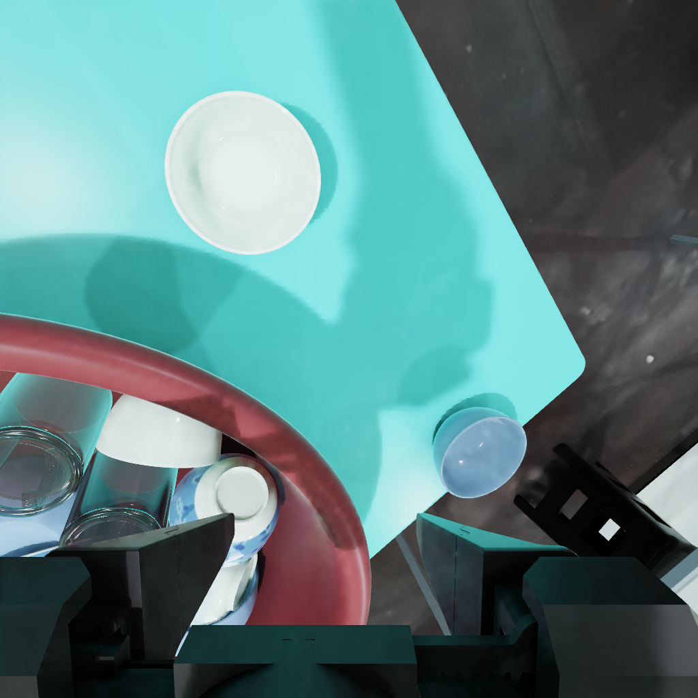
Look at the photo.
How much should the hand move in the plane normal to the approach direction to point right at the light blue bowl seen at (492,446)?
right: 16.5 centimetres, down: 5.6 centimetres
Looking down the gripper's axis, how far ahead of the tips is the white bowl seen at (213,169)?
~9.2 centimetres
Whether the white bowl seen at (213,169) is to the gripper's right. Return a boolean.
false
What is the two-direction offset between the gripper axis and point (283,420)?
left: 2.3 centimetres, up: 3.9 centimetres
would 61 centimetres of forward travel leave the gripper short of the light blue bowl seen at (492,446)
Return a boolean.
false
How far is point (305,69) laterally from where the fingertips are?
left: 1.9 centimetres
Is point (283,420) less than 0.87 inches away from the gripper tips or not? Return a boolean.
false
